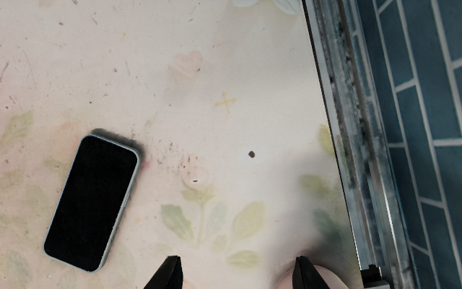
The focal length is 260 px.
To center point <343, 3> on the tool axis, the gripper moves 137 mm right and 87 mm up.
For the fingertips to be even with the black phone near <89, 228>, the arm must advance 144 mm.
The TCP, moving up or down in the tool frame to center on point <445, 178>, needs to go 56 mm down.
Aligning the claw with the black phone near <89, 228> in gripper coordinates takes 166 mm left and 138 mm down.
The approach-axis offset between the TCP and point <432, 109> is 167 mm.
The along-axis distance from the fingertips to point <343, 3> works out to 324 mm.
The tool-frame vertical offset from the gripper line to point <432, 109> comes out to 1 mm up.
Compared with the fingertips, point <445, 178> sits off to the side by 194 mm right.
